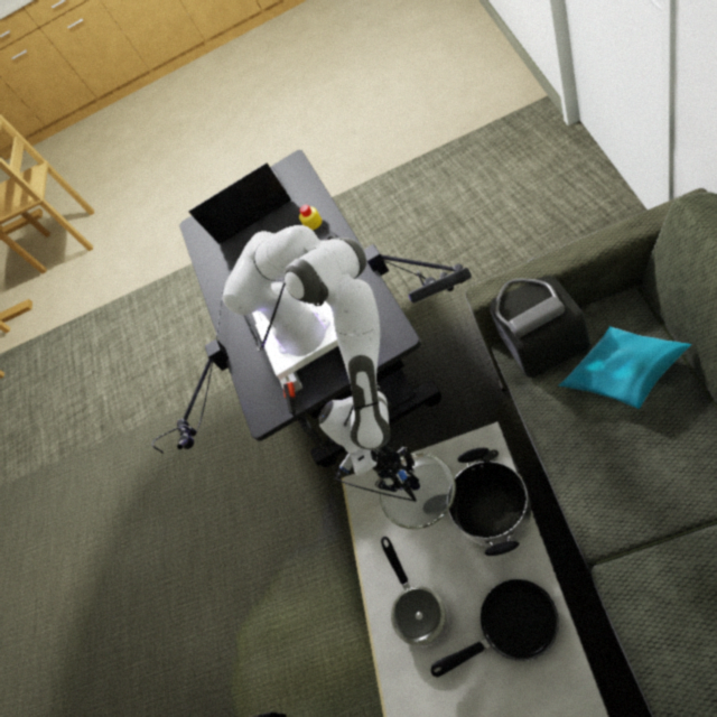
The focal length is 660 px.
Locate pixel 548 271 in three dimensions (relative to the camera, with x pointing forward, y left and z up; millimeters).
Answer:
(2133, -609, 279)

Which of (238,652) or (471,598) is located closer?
(471,598)

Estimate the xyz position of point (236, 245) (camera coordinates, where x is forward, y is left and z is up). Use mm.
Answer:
(2601, 476, 441)

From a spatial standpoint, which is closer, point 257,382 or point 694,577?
point 694,577

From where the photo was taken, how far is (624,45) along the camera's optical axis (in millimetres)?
2369

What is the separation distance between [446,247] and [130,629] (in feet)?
7.116

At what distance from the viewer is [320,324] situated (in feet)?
6.758

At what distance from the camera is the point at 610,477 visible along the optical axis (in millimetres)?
1921

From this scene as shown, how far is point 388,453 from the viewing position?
5.909 feet

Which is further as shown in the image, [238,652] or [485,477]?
[238,652]

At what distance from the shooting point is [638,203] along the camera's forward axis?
113.80 inches

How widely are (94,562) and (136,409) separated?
2.522 feet

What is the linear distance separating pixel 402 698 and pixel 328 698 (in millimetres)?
612

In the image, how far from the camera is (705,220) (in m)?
1.856

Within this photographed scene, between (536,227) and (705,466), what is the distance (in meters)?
1.492

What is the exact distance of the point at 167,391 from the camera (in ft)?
10.977

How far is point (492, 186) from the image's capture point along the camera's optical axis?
3.259 m
